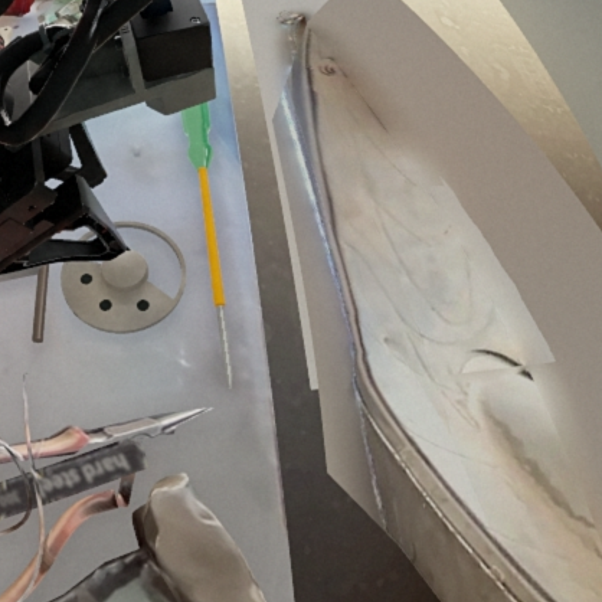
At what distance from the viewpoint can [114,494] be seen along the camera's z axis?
0.30 metres

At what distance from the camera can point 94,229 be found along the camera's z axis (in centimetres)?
25.6

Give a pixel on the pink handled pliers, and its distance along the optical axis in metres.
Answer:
[59, 445], 0.317 metres

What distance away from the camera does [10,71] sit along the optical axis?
7.48 inches

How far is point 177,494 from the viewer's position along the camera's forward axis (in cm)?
29.5

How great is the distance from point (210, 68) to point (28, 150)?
8.1 centimetres

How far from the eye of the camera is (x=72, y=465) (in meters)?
0.31

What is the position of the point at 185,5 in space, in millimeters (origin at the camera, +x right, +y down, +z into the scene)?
(-42, -117, 203)

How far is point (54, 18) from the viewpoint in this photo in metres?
0.50

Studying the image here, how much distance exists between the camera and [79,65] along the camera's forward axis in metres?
0.18

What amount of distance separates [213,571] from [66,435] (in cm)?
12.4

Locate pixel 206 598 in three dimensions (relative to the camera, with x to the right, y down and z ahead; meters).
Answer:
(-0.046, 0.158, 0.273)

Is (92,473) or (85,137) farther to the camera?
(92,473)

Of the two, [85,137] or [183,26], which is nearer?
[183,26]

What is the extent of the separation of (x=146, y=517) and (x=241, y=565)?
0.193 feet

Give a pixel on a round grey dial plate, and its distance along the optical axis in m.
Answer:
[113, 303], 0.371 m

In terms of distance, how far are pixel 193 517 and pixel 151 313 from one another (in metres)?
0.14

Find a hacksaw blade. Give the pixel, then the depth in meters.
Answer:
(84, 470), 0.313 meters

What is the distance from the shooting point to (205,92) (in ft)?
0.76
